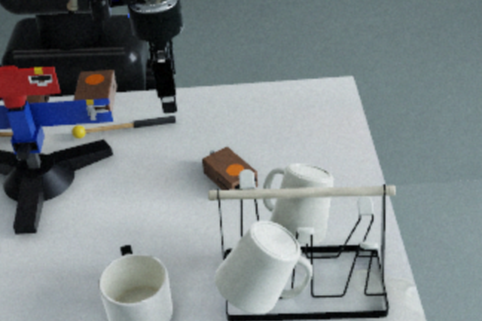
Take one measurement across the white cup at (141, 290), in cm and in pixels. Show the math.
Physical size ≈ 8.6 cm
Opposite edges: (101, 296), (169, 287)
Apparent size = √((169 - 101)² + (296 - 287)²) = 69 px
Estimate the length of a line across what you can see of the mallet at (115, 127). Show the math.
Physical size ≈ 18.0 cm
Opposite edges: (71, 132), (175, 121)
Apparent size = √((175 - 71)² + (132 - 121)²) = 105 px
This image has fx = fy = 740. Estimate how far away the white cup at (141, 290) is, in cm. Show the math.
Depth = focal length × physical size / apparent size = 740 × 8.6 / 69 = 92.2 cm
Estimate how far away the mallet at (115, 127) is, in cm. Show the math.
Depth = focal length × physical size / apparent size = 740 × 18.0 / 105 = 126.9 cm
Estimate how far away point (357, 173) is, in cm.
120.1
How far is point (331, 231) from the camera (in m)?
1.10
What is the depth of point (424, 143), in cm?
243.6
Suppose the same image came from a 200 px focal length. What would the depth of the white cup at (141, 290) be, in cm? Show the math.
Depth = focal length × physical size / apparent size = 200 × 8.6 / 69 = 24.9 cm
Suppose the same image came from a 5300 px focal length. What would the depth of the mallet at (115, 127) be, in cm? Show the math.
Depth = focal length × physical size / apparent size = 5300 × 18.0 / 105 = 908.6 cm
